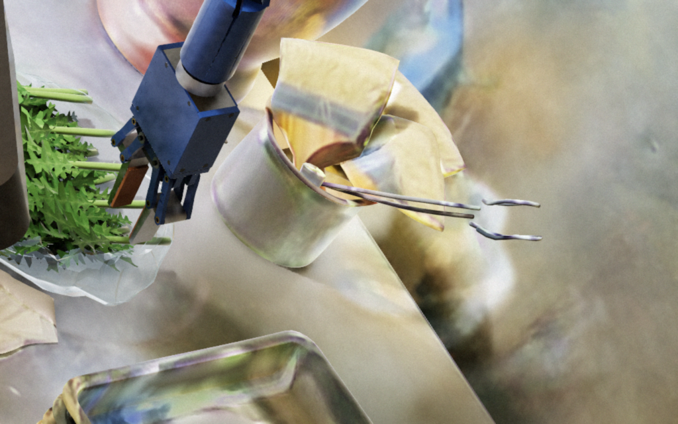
depth to the green leafy stalk at [42, 128] (feet): 7.3
the metal container at [243, 199] depth from viewpoint (feet): 7.6
true distance the green leafy stalk at [42, 128] to the metal container at [243, 199] (feet): 0.7
the point at [587, 123] depth (feet): 7.8
lens-to-point at [561, 113] distance (feet): 7.9
camera depth of the point at [552, 248] (feet): 7.9
